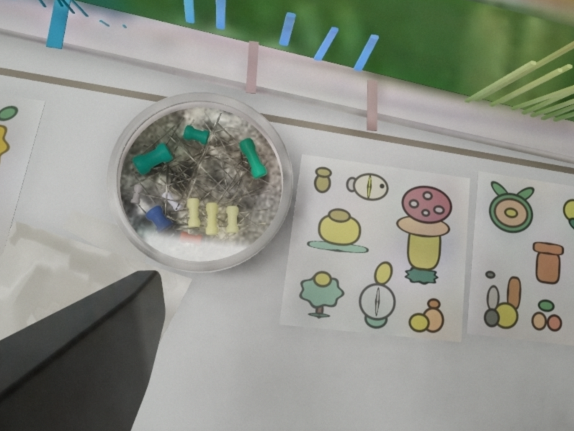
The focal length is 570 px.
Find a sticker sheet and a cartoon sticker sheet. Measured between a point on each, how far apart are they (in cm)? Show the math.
Sticker sheet: at (546, 228), depth ≈ 24.3 cm
Cartoon sticker sheet: at (350, 236), depth ≈ 22.8 cm
Gap across the image ≈ 8.4 cm
Depth gap = 24.3 - 22.8 = 1.5 cm
Straight-line distance = √(gap across the image² + depth gap²) = √(8.4² + 1.5²) = 8.5 cm
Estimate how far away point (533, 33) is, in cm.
24.8
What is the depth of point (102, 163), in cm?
21.8
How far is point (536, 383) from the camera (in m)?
0.235
